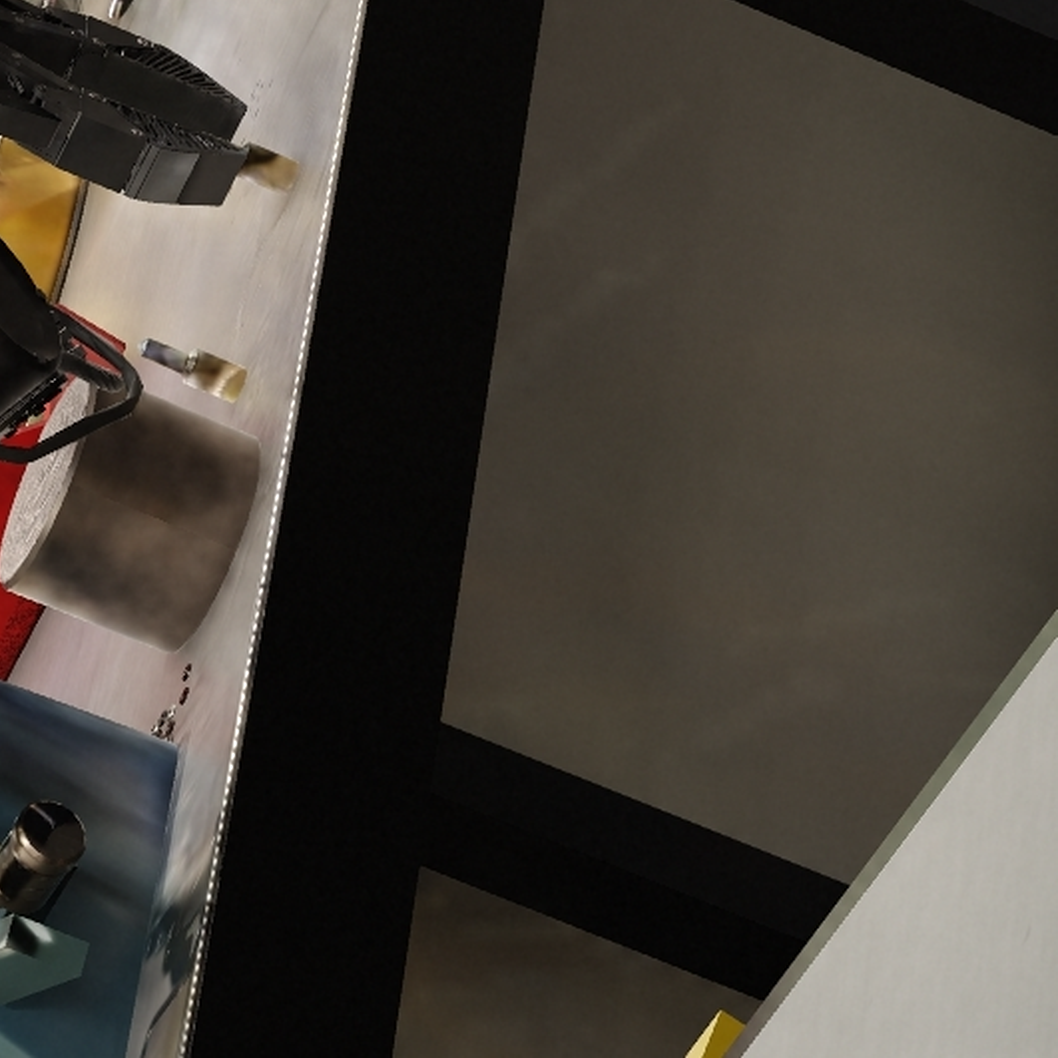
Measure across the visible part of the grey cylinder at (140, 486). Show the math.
Real size ≈ 9.0 cm
Edges: (87, 621), (173, 403)
Size in pixels = sqrt((173 - 87)^2 + (621 - 403)^2) = 234 px
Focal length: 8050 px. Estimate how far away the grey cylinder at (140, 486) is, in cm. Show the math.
Depth = focal length * real size / size in pixels = 8050 * 9.0 / 234 = 309.6 cm
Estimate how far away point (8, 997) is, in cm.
292.5
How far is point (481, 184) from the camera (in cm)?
322.7
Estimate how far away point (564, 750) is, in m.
4.170
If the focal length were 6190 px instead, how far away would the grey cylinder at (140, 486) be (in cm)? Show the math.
Depth = focal length * real size / size in pixels = 6190 * 9.0 / 234 = 238.1 cm
